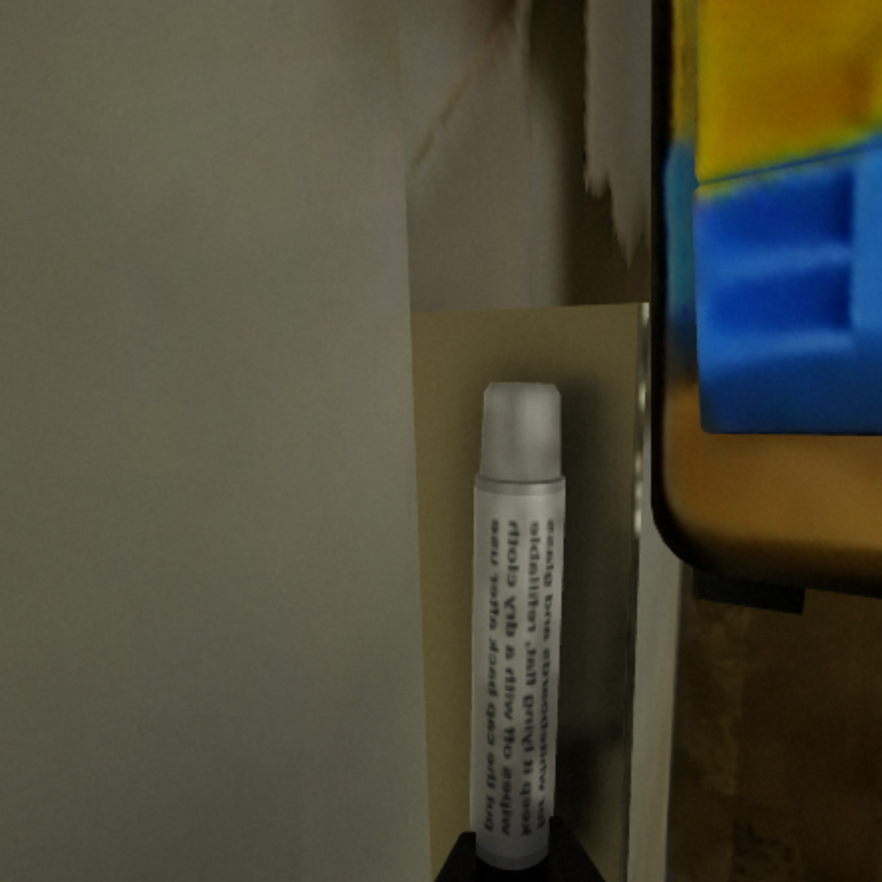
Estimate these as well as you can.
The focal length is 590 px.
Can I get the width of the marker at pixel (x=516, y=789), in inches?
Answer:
Around 0.7 inches
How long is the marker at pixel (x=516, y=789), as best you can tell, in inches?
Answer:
Around 3.8 inches
